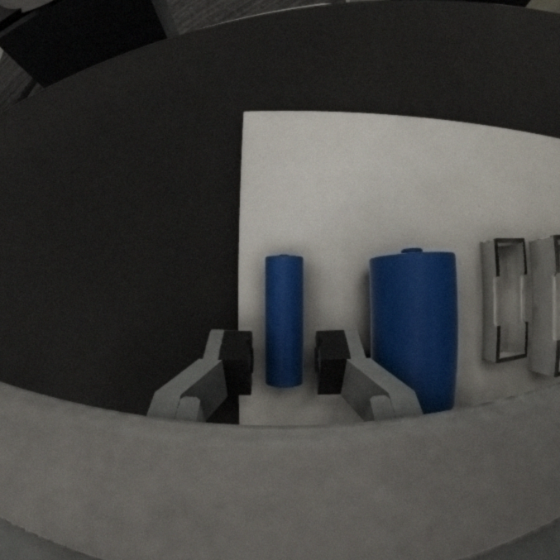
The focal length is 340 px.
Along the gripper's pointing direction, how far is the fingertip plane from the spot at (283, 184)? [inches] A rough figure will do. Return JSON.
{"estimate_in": 2}
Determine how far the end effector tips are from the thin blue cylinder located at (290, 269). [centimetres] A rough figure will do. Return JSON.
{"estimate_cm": 3}
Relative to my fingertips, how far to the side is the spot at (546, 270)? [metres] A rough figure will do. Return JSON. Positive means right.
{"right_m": 0.12}
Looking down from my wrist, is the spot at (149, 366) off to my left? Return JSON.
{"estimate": true}
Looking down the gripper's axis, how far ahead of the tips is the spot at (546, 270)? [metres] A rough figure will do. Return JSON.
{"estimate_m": 0.01}
